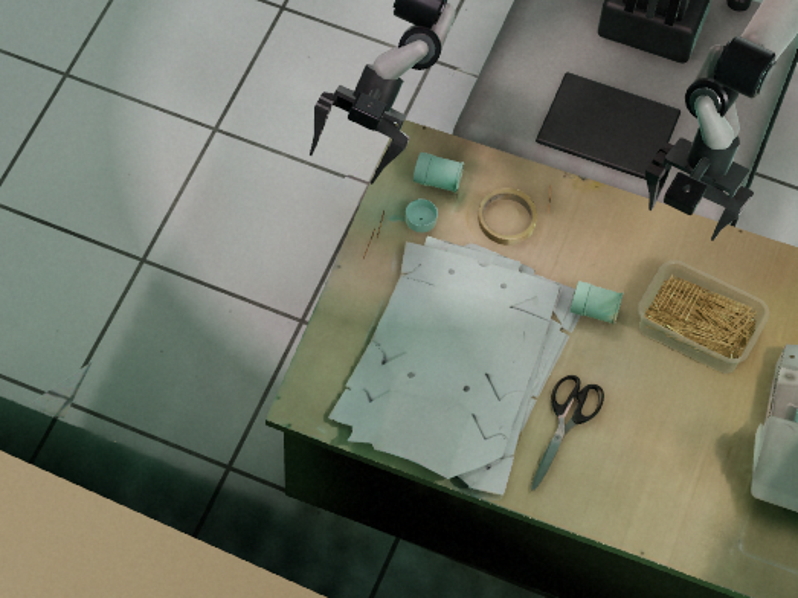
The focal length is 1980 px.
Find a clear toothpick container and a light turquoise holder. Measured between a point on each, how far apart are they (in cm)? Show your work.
Clear toothpick container: pixel (672, 267), depth ≈ 292.3 cm
Light turquoise holder: pixel (426, 165), depth ≈ 300.6 cm
Offset across the image ≈ 39.2 cm
Depth offset = 300.6 - 292.3 = 8.3 cm
Distance = √(offset across the image² + depth offset²) = √(39.2² + 8.3²) = 40.1 cm
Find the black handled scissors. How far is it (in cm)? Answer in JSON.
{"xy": [560, 432], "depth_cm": 283.5}
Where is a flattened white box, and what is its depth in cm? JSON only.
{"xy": [490, 481], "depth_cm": 279.9}
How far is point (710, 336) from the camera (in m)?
2.89
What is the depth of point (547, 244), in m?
2.99
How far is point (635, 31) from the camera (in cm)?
324.8
